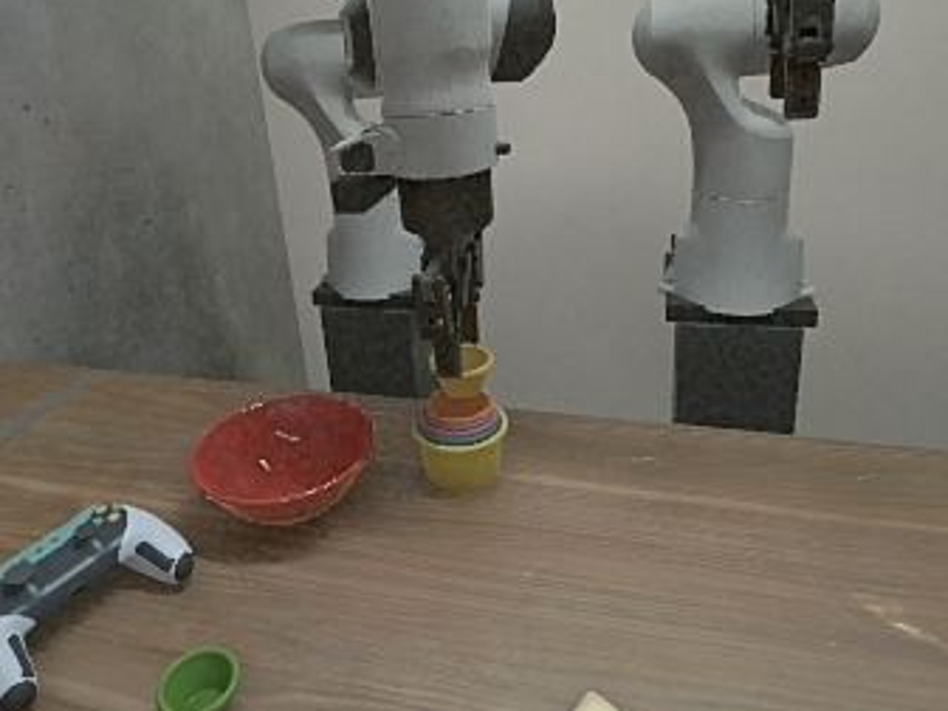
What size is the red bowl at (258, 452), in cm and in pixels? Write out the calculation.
True size ≈ 15.8 cm
Opposite edges: (189, 459), (366, 459)
Apparent size = 366 − 189 = 177 px
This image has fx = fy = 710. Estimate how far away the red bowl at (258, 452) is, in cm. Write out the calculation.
Distance = focal length × true size / apparent size = 710 × 15.8 / 177 = 63.4 cm
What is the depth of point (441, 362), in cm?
57.8
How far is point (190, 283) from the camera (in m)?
1.465
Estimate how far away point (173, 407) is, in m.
0.816
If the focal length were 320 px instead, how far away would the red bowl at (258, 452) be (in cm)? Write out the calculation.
Distance = focal length × true size / apparent size = 320 × 15.8 / 177 = 28.6 cm
